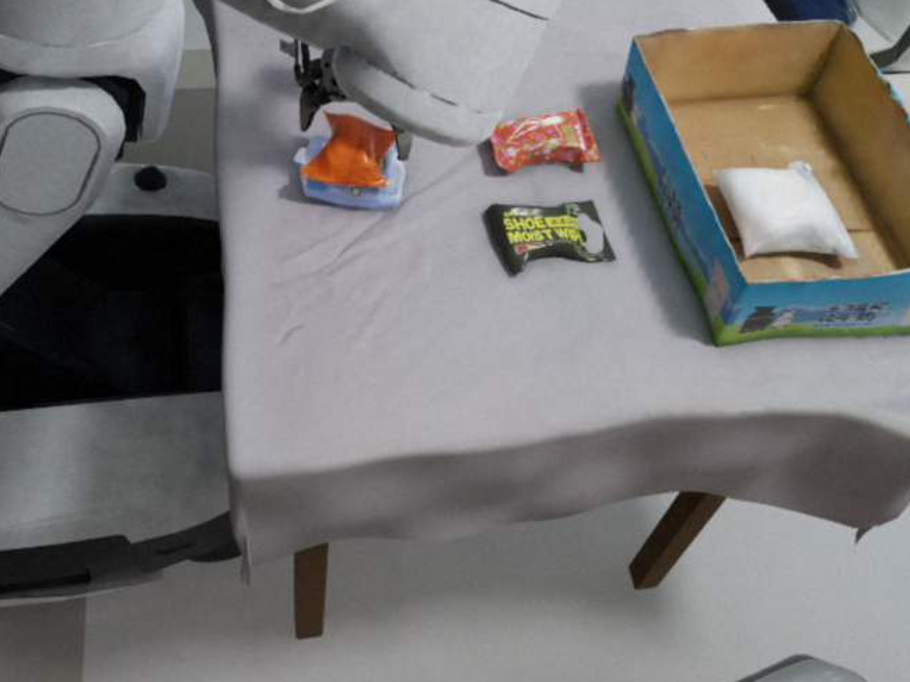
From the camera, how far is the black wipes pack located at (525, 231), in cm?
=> Looks like 103.4cm.
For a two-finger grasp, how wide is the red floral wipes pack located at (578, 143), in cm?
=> That'd be about 5.2cm.
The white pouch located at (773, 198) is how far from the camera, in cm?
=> Looks like 105.2cm.
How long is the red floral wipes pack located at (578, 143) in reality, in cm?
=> It's 11.3cm long.
